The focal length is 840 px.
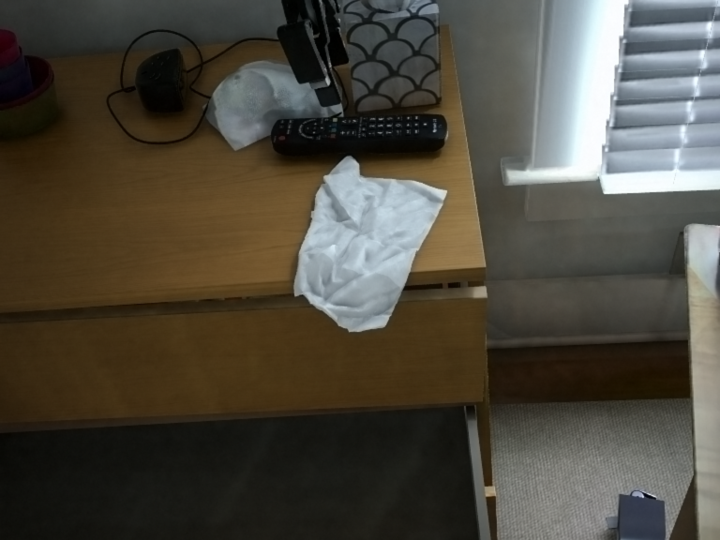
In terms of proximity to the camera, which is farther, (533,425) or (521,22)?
(533,425)

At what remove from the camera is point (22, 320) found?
94.8 cm

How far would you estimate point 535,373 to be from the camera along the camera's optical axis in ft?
5.624

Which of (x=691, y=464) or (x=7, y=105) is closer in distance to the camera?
(x=7, y=105)

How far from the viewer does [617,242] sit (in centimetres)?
156.9

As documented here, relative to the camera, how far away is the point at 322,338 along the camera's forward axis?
968mm

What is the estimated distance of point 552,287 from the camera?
164.5 centimetres

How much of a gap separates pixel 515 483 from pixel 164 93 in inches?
36.66

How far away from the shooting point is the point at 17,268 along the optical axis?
37.08 inches

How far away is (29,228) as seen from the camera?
987 millimetres

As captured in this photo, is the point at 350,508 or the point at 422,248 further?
the point at 350,508

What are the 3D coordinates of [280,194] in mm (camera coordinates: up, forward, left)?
(89, 987, 93)

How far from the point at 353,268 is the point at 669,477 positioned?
36.42 inches

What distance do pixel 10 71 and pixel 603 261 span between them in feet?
3.554

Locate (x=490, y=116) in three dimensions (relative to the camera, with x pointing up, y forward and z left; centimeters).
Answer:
(24.9, 136.4, -21.3)

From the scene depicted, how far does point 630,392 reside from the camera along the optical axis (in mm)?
1660

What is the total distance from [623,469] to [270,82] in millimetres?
971

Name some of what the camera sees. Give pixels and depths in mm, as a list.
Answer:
- flat white paper towel (362, 291): 870 mm
- patterned tissue box (412, 69): 1038 mm
- black remote control (412, 130): 1004 mm
- red rimmed bowl (32, 112): 1094 mm
